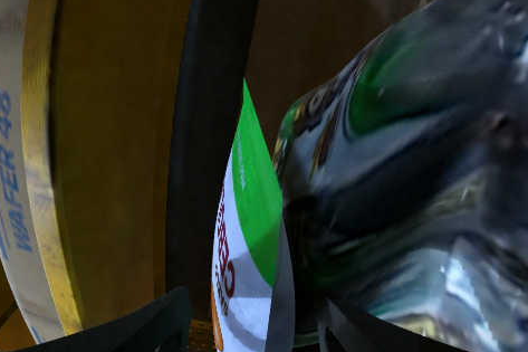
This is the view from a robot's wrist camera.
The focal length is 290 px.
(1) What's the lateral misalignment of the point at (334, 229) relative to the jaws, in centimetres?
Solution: For the point at (334, 229): 3 centimetres right.
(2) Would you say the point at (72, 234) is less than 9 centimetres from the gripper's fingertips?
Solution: no
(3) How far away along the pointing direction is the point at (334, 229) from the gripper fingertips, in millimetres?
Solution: The point at (334, 229): 6 millimetres.
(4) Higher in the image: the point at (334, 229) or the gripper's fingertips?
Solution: In the image, the point at (334, 229) appears higher than the gripper's fingertips.
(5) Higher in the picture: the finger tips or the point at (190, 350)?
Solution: The finger tips are higher in the picture.
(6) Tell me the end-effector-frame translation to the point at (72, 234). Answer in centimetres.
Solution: Go 17 centimetres left, 5 centimetres down and 13 centimetres forward.
